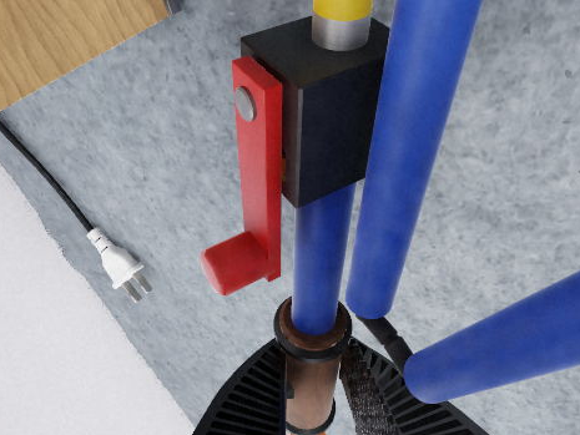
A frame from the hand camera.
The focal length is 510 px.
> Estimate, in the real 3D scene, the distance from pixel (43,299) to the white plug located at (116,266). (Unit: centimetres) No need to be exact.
8 centimeters
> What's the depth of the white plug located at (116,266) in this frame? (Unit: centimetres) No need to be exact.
31 centimeters
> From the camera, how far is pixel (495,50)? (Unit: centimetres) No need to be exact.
15 centimeters
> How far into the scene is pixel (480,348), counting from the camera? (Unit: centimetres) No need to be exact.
7 centimeters
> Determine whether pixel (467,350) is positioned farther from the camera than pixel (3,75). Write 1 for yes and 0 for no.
0
